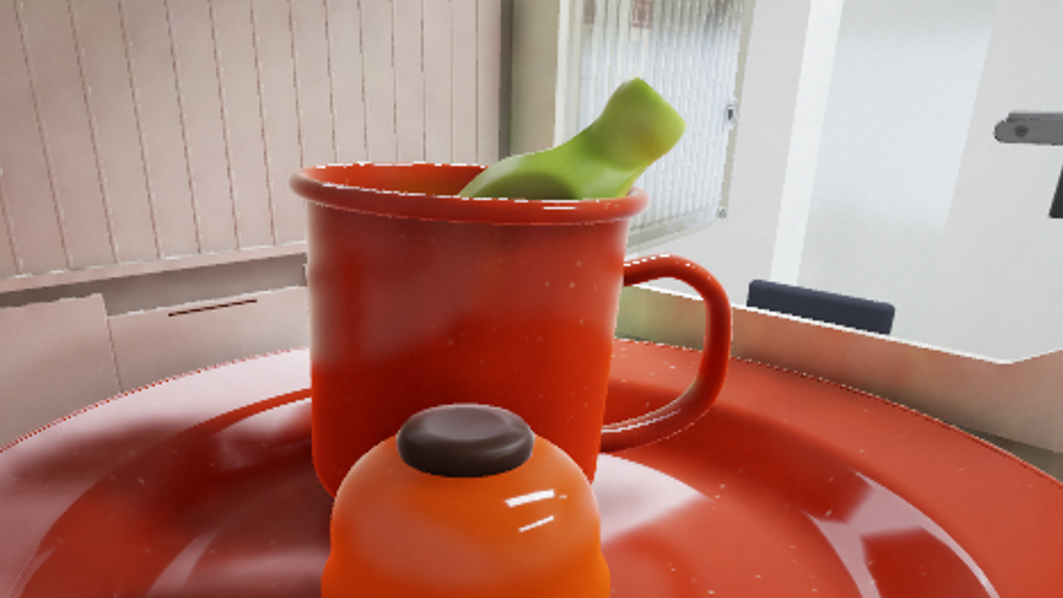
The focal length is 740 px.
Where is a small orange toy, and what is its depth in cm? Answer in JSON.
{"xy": [520, 583], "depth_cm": 11.2}
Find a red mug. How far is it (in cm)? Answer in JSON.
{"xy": [433, 335], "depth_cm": 15.7}
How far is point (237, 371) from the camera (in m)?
0.246
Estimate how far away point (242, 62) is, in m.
0.240
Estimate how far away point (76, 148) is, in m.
0.217
